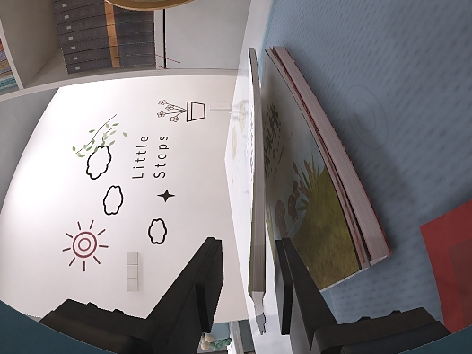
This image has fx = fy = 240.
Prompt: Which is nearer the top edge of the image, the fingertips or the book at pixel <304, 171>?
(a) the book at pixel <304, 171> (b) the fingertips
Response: a

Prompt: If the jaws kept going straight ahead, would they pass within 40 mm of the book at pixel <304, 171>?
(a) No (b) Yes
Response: a

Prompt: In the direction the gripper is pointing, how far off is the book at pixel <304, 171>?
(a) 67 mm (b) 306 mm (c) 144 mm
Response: a

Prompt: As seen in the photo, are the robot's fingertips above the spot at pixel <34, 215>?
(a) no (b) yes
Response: a

